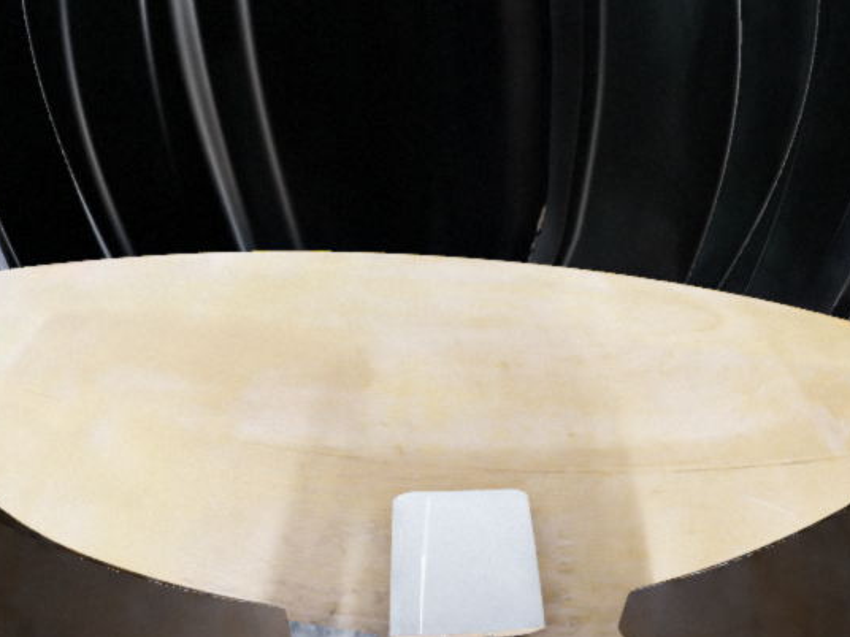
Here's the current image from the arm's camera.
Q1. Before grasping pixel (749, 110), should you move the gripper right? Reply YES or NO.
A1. YES

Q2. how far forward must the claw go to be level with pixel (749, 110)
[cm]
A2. 13.1 centimetres

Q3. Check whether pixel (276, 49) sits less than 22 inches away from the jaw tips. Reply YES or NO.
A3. YES

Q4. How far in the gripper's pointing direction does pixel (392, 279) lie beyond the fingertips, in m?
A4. 0.172 metres

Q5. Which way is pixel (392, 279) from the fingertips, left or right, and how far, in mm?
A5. 22 millimetres to the left

